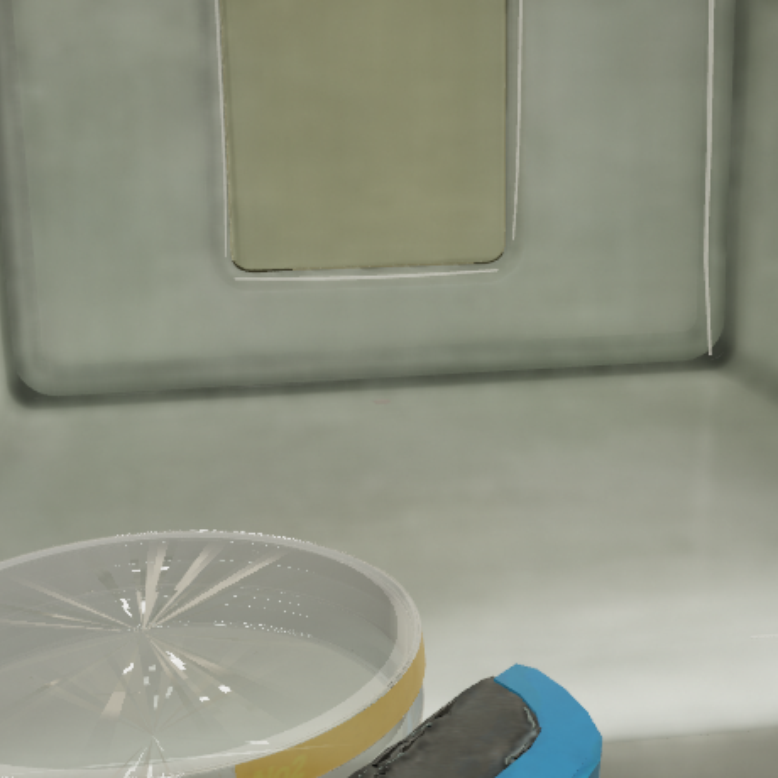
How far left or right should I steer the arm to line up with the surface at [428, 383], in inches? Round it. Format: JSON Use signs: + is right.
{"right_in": 1}
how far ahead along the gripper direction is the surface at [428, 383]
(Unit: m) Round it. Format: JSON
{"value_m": 0.30}
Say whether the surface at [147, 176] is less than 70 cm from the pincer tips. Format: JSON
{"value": true}
